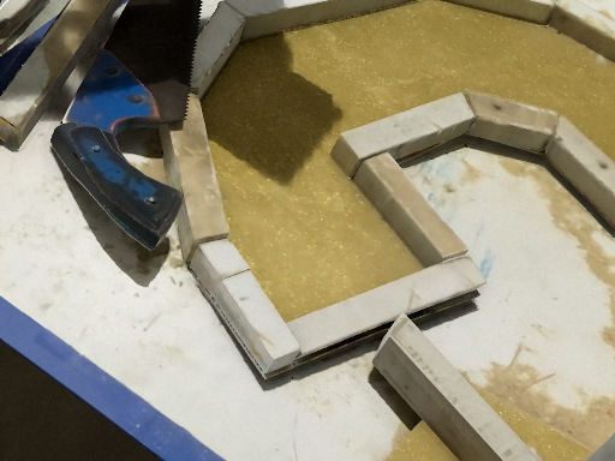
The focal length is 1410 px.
Estimate depth: the hand saw @ (139, 58).
A) 1607 mm
B) 1078 mm
C) 723 mm
Answer:
B) 1078 mm
What's the spatial distance between the long wooden plank @ (42, 66) and the long whitish-grey bar @ (446, 411)?
A) 388 mm
B) 182 mm
Answer:
A) 388 mm
Along the viewing direction, how far away is the long whitish-grey bar @ (446, 411)?
A) 939 mm
B) 1783 mm
Answer:
A) 939 mm
